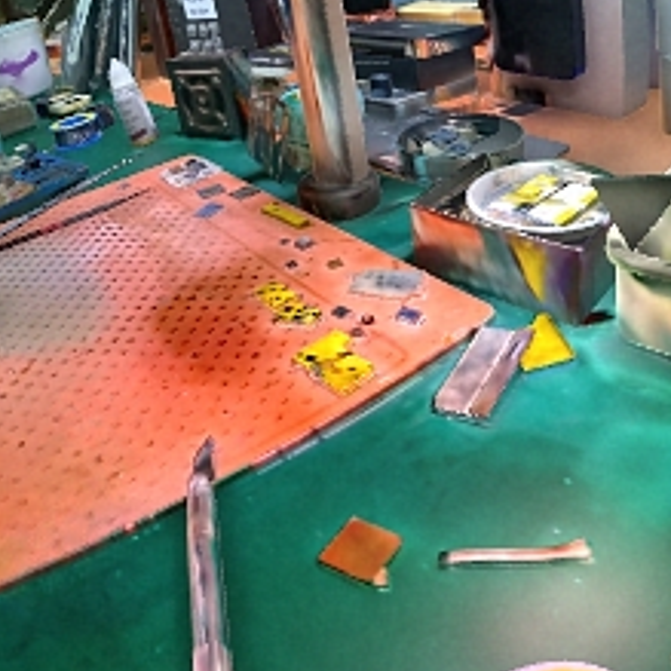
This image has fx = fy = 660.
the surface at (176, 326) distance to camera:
23.6 cm
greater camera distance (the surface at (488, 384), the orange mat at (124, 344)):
the orange mat at (124, 344)
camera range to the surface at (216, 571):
14.3 cm
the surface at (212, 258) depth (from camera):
27.5 cm
